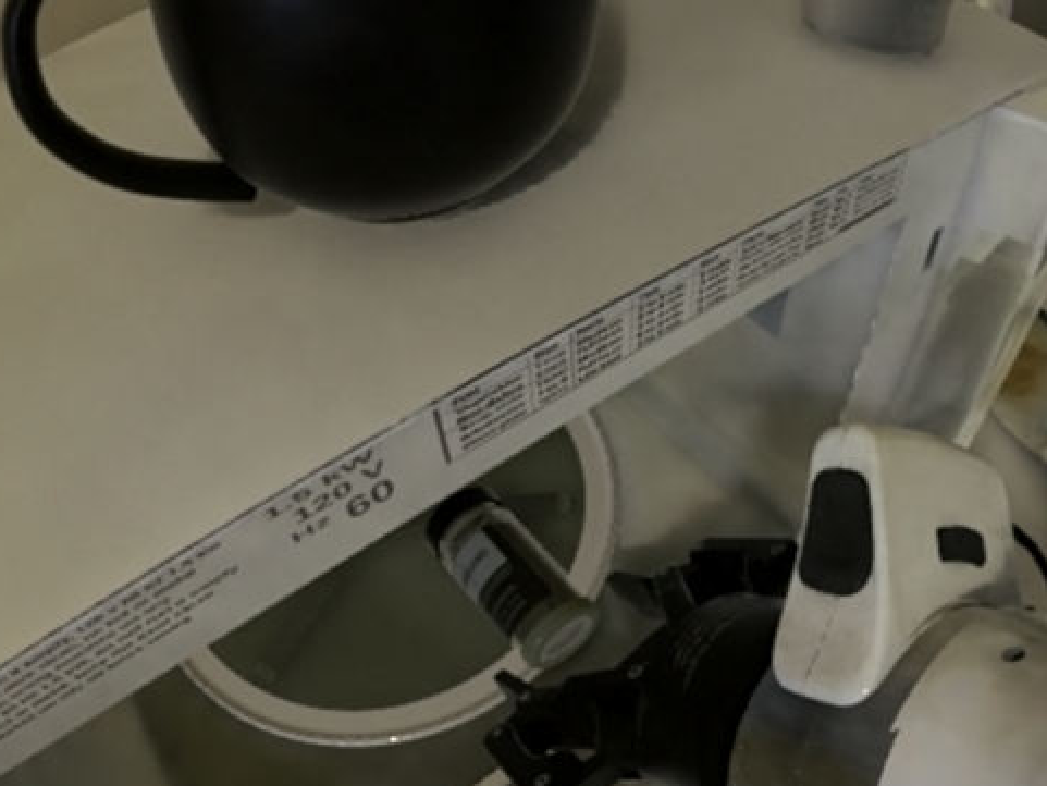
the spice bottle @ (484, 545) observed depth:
370mm
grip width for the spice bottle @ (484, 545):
42mm
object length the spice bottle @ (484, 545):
89mm
